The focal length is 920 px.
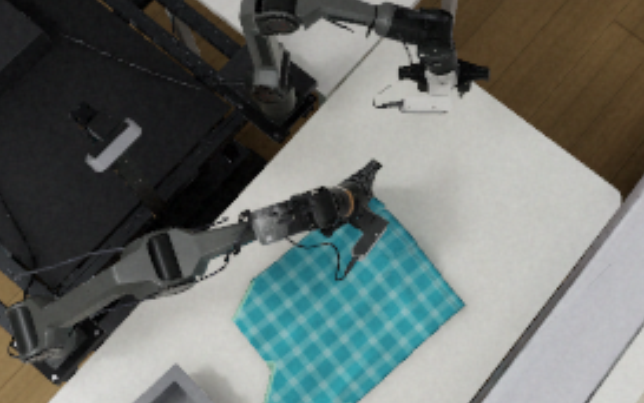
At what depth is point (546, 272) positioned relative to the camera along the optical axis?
1767 mm

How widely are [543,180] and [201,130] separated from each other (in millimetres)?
694

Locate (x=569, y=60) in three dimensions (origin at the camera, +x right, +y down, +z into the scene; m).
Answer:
(0.744, -0.427, 2.716)

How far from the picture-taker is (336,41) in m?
1.95

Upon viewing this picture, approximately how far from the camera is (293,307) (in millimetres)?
1770

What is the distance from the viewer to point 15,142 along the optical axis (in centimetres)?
191.2

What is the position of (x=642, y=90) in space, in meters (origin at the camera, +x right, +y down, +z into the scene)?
(0.958, -0.333, 2.673)

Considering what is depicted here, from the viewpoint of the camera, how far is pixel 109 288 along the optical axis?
4.804 feet

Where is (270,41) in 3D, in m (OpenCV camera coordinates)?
(-0.084, -0.267, 1.569)

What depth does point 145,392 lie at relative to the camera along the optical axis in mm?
1667

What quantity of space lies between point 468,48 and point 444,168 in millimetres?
1002

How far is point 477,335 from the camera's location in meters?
1.74

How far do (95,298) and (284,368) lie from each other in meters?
0.41

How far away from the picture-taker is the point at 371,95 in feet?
6.23

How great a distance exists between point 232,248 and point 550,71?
1.56 meters

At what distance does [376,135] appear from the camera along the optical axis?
1.87 m
